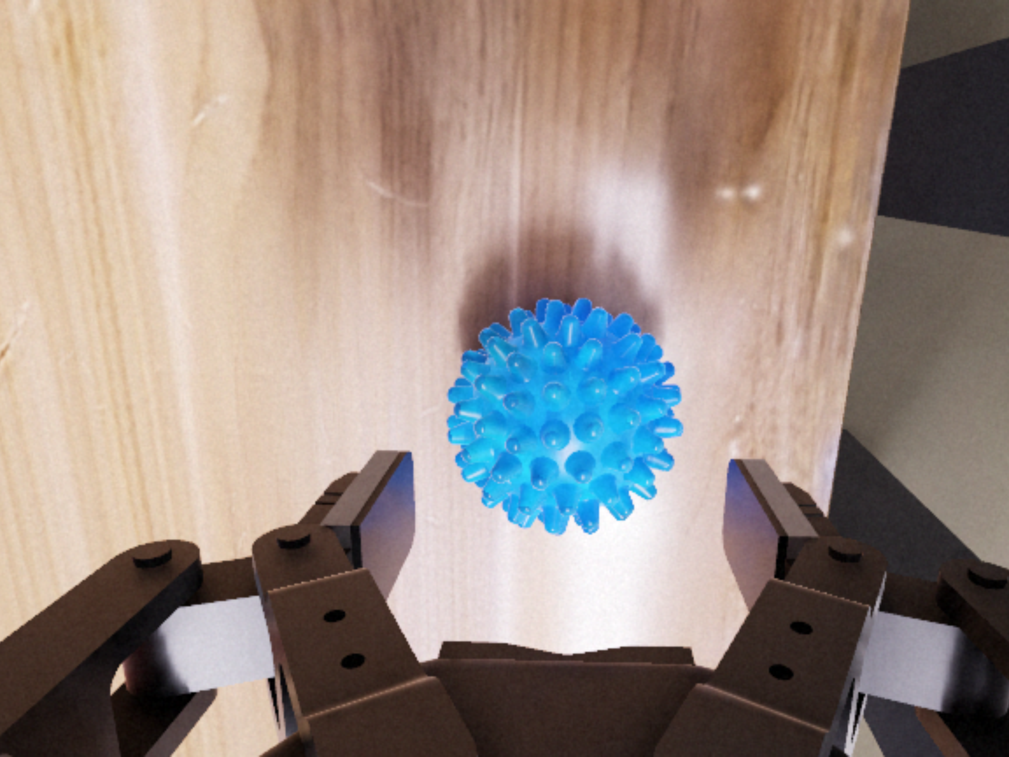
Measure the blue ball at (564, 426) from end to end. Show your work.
Real size ≈ 6.4 cm
Edges: (564, 303), (564, 532)
Size in pixels = 532 - 303 = 229 px
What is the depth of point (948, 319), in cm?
111.1
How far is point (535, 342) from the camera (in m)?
0.186
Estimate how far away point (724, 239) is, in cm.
22.2
